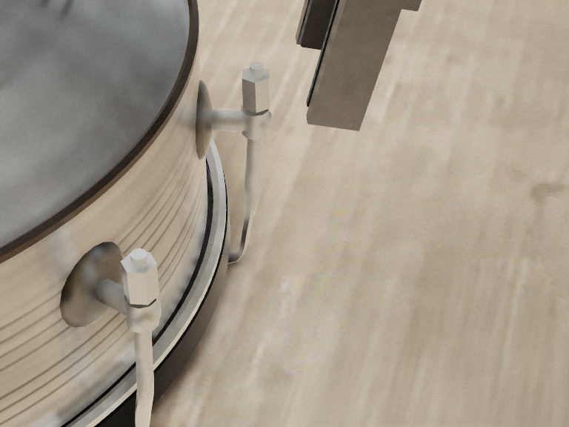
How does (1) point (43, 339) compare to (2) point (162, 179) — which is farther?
(2) point (162, 179)

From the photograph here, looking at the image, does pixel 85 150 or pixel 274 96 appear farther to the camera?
pixel 274 96

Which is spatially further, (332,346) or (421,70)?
(421,70)

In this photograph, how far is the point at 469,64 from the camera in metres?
0.573

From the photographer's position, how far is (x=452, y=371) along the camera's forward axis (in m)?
0.444

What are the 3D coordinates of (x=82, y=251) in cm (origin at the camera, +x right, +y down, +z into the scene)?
(-5.3, 1.0, 38.1)

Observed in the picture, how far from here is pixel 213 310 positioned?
0.458 meters

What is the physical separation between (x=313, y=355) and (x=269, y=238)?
5.8 cm

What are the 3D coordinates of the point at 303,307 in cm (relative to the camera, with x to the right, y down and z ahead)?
(0.6, 3.0, 46.7)

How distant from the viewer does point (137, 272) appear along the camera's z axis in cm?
36.9

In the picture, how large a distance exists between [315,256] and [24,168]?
140 millimetres

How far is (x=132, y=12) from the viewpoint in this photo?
0.427m

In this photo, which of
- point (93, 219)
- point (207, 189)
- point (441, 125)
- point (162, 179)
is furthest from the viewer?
point (441, 125)

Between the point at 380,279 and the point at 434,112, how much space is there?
9.7cm

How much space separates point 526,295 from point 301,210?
0.085 metres

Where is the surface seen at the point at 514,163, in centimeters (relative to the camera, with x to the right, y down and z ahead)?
(8.3, -1.8, 52.4)

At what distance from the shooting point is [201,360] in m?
0.449

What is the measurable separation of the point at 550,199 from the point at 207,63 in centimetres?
15.2

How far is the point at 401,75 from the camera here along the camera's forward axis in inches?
22.37

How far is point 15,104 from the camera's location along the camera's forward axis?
382 mm

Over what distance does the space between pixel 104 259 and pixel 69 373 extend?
0.036 metres

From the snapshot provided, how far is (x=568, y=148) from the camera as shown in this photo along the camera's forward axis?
1.739 feet

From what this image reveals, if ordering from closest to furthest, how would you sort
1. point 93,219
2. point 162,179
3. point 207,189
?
1. point 93,219
2. point 162,179
3. point 207,189
